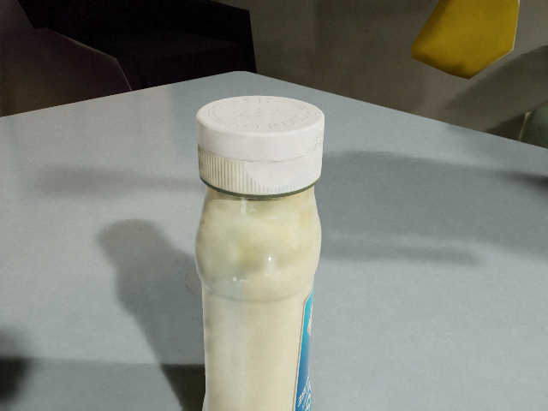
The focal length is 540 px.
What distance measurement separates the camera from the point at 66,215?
0.393 metres

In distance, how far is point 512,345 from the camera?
277 mm

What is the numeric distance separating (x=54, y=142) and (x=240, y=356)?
0.416 meters

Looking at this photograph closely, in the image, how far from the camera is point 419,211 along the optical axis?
41.0cm

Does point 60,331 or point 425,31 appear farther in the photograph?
point 425,31

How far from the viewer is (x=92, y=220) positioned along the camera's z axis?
0.387 meters

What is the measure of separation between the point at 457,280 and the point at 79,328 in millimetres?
221

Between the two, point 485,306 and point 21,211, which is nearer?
point 485,306

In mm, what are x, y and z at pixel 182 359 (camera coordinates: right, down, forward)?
(-45, 75, 263)

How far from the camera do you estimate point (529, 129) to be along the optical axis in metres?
1.530

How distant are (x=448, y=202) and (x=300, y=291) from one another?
28.5cm

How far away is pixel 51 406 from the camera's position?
0.235 metres

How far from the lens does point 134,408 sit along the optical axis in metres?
0.235

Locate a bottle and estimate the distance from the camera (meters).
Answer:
[277, 268], 0.162 meters

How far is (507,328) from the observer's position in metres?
0.289

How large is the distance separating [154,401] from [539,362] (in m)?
0.187

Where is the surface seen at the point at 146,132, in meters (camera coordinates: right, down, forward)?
(-0.132, -0.076, 0.559)

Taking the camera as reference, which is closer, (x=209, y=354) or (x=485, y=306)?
(x=209, y=354)
